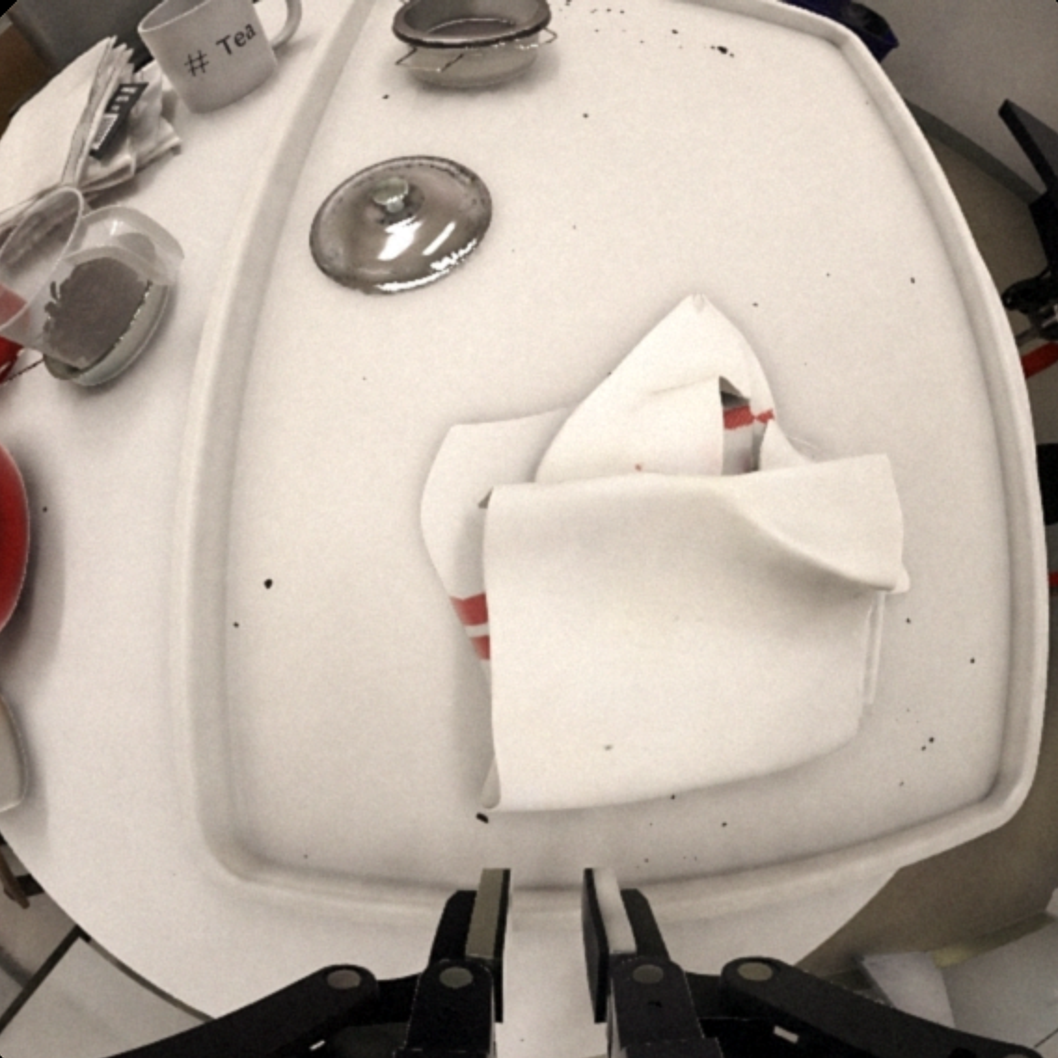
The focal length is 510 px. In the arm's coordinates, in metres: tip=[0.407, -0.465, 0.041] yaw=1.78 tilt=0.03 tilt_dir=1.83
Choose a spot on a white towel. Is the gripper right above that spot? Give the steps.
White towel: pixel (721, 557)
Where the gripper would land: (536, 775)
Offset right in the image ≈ 0.054 m
Offset up in the image ≈ 0.088 m
Image right, in the arm's axes = (cos(yaw), sin(yaw)) = (cos(1.78), sin(1.78)) = (-0.208, 0.978)
Image up, in the arm's axes = (-sin(yaw), cos(yaw)) = (-0.978, -0.208)
Move = offset right × image right + offset up × image up = 0.054 × (-0.208, 0.978) + 0.088 × (-0.978, -0.208) = (-0.097, 0.035) m
Target = tip + move = (0.407, -0.465) + (-0.097, 0.035) = (0.310, -0.430) m
Distance to move = √((-0.097)² + 0.035²) = 0.103 m
Lined up (within 0.02 m)? 0.103 ≥ 0.02, so no
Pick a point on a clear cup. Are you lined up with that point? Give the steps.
Clear cup: pixel (71, 261)
Where the gripper would land: (536, 775)
Offset right in the image ≈ -0.211 m
Offset up in the image ≈ 0.215 m
Image right, in the arm's axes = (cos(yaw), sin(yaw)) = (cos(1.78), sin(1.78)) = (-0.208, 0.978)
Image up, in the arm's axes = (-sin(yaw), cos(yaw)) = (-0.978, -0.208)
Move = offset right × image right + offset up × image up = -0.211 × (-0.208, 0.978) + 0.215 × (-0.978, -0.208) = (-0.166, -0.251) m
Target = tip + move = (0.407, -0.465) + (-0.166, -0.251) = (0.241, -0.716) m
Distance to move = √((-0.166)² + (-0.251)²) = 0.301 m
Lined up (within 0.02 m)? 0.301 ≥ 0.02, so no
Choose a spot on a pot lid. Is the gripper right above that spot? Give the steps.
Pot lid: pixel (388, 237)
Where the gripper would land: (536, 775)
Offset right in the image ≈ -0.072 m
Offset up in the image ≈ 0.240 m
Image right, in the arm's axes = (cos(yaw), sin(yaw)) = (cos(1.78), sin(1.78)) = (-0.208, 0.978)
Image up, in the arm's axes = (-sin(yaw), cos(yaw)) = (-0.978, -0.208)
Move = offset right × image right + offset up × image up = -0.072 × (-0.208, 0.978) + 0.240 × (-0.978, -0.208) = (-0.220, -0.120) m
Target = tip + move = (0.407, -0.465) + (-0.220, -0.120) = (0.187, -0.585) m
Distance to move = √((-0.220)² + (-0.120)²) = 0.251 m
Lined up (within 0.02 m)? 0.251 ≥ 0.02, so no
